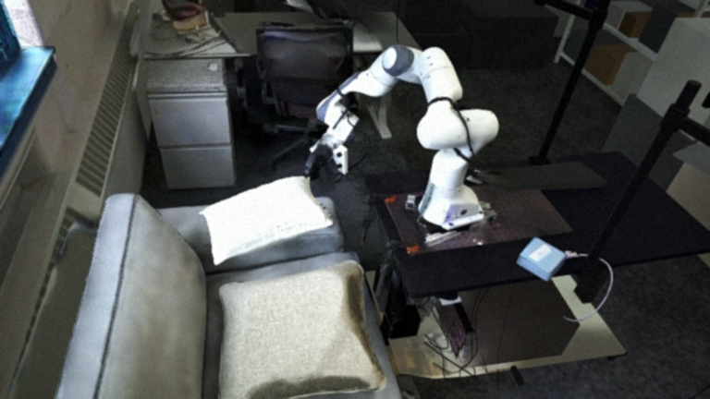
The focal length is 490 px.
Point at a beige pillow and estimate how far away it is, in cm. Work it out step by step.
Pixel: (325, 345)
Endpoints: (222, 338), (365, 325)
Size in the image = sqrt((365 - 222)^2 + (338 - 325)^2) = 144 px
Physical size: about 46.6 cm
Depth = focal length * physical size / size in the image = 490 * 46.6 / 144 = 158.6 cm
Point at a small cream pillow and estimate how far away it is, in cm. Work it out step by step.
Pixel: (236, 226)
Endpoints: (210, 235), (315, 198)
Size in the image = sqrt((315 - 210)^2 + (235 - 198)^2) = 111 px
Physical size: about 37.4 cm
Depth = focal length * physical size / size in the image = 490 * 37.4 / 111 = 165.1 cm
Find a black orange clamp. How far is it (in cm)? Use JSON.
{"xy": [413, 247], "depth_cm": 161.4}
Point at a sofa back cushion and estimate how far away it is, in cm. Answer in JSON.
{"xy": [117, 354], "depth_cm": 121.5}
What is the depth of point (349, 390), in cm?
148.6
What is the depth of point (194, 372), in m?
1.51
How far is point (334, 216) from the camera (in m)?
2.11
